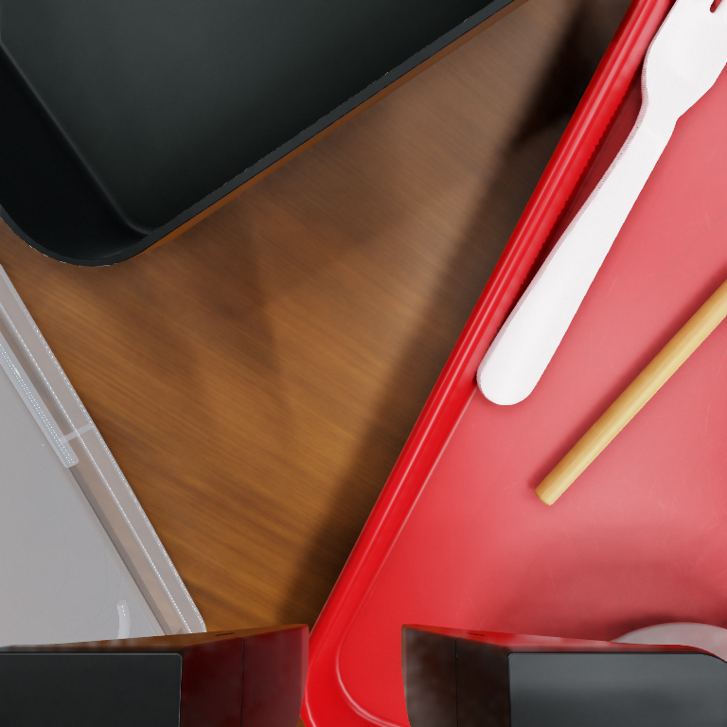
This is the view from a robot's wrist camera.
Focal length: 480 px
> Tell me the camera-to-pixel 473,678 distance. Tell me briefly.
The depth is 6.7 centimeters.
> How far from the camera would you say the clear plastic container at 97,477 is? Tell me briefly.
About 18.4 centimeters from the camera.
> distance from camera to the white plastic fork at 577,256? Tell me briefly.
The depth is 15.5 centimeters.
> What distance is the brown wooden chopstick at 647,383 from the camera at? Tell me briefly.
Estimated at 16.7 centimeters.
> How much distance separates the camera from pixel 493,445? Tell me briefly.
About 17.9 centimeters.
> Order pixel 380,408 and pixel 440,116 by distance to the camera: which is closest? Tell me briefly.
Pixel 440,116 is closest.
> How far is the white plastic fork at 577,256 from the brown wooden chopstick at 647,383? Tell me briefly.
Looks like 5.3 centimeters.
